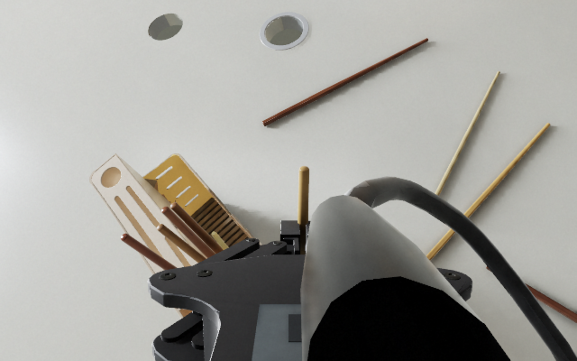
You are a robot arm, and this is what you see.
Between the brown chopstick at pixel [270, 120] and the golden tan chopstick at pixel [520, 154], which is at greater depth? brown chopstick
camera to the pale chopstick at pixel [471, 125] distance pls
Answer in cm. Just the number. 49.2
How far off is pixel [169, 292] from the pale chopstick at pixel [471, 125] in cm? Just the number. 46.6
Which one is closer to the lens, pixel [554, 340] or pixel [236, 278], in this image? pixel [554, 340]
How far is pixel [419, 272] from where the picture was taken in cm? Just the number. 1.8
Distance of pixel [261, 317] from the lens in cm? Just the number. 9.5
